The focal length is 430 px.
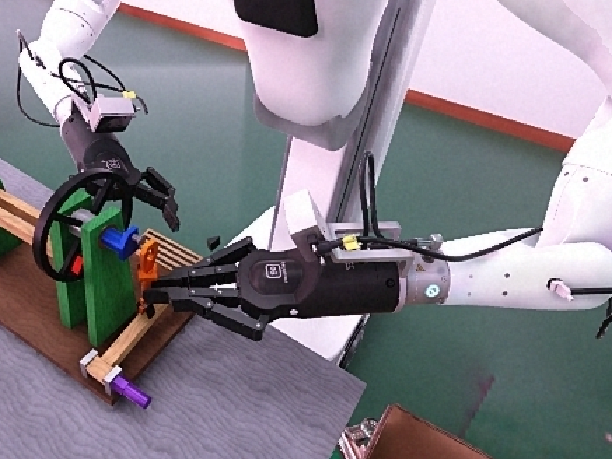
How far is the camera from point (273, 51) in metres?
0.706

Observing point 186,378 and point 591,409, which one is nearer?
point 186,378

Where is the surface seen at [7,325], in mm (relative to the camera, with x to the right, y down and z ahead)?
(-333, 108, 443)

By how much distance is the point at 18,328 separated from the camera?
1.457 ft

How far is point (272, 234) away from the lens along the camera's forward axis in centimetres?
131.1

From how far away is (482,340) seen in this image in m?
1.754

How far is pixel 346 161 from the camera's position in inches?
42.17

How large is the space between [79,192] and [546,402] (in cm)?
167.6

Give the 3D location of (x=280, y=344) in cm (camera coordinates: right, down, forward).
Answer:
(-3.4, 13.6, 52.0)

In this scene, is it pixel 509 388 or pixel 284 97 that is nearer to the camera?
pixel 284 97

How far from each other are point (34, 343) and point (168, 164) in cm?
194.4

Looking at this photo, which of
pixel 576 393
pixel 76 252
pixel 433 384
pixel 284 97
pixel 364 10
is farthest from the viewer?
pixel 576 393

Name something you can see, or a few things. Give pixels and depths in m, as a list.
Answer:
- treadle (98, 371): 0.408 m
- crankshaft (132, 237): 0.378 m
- flywheel (60, 276): 0.379 m

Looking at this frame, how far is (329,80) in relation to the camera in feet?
2.398

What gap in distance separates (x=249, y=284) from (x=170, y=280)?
81mm

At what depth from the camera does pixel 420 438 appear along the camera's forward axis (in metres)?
0.462

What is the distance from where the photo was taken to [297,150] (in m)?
1.113

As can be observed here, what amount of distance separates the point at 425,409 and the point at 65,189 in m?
1.400
